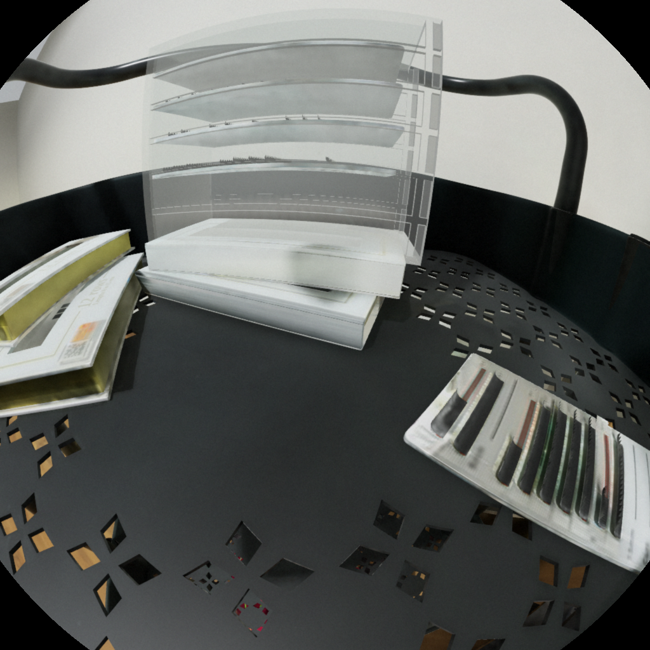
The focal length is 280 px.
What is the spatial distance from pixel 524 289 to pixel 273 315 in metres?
0.182

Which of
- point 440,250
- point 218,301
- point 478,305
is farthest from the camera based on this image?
point 440,250

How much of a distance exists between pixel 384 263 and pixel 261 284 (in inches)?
1.84

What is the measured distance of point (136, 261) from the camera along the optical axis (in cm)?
12.8

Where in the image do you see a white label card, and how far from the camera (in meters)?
(595, 471), 0.043 meters

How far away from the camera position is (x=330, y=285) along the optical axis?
0.102 m

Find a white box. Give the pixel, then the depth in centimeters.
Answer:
(341,314), 8.6 centimeters

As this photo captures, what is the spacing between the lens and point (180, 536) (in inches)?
1.44

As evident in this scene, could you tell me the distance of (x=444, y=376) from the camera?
8.3 centimetres

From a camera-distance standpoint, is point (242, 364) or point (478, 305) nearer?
point (242, 364)

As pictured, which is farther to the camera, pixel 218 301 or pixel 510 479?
pixel 218 301

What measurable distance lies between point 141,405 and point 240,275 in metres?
0.063

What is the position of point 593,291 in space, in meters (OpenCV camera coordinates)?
(0.163, -0.020, 0.111)

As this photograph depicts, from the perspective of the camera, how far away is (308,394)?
75mm

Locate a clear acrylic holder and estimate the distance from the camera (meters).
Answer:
[317,121], 0.072 meters

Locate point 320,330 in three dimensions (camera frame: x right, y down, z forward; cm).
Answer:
(-0.2, 0.2, 9.3)

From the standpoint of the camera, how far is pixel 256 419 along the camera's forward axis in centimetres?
6.5

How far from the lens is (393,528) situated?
25.8 cm

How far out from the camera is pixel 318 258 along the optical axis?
97mm

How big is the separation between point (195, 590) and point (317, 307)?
0.082m
